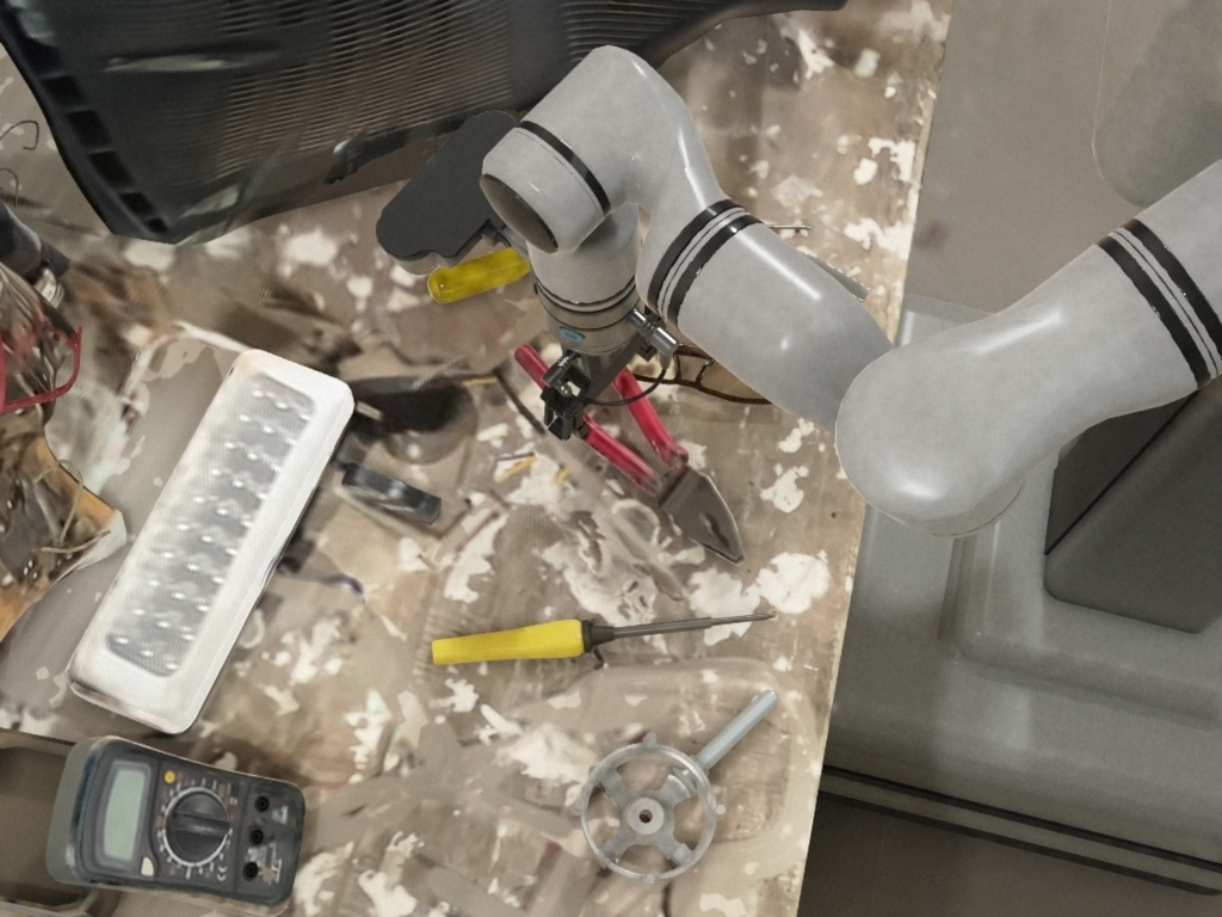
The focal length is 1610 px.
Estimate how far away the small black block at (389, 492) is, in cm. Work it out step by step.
Physical size ~ 6.7 cm
Endpoints: (344, 474), (439, 513)
Apparent size = sqrt((439 - 344)**2 + (513 - 474)**2) = 103 px
Depth = focal length * physical size / apparent size = 1610 * 6.7 / 103 = 104.7 cm
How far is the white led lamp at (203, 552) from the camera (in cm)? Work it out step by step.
Physical size ~ 25.1 cm
Endpoints: (122, 715), (298, 365)
Apparent size = sqrt((298 - 122)**2 + (715 - 365)**2) = 392 px
Depth = focal length * physical size / apparent size = 1610 * 25.1 / 392 = 103.1 cm
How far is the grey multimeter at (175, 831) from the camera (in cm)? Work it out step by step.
Physical size ~ 7.5 cm
Endpoints: (164, 897), (189, 759)
Apparent size = sqrt((189 - 164)**2 + (897 - 759)**2) = 140 px
Depth = focal length * physical size / apparent size = 1610 * 7.5 / 140 = 86.2 cm
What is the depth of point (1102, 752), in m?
1.486
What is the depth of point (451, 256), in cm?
84.1
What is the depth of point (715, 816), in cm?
96.3
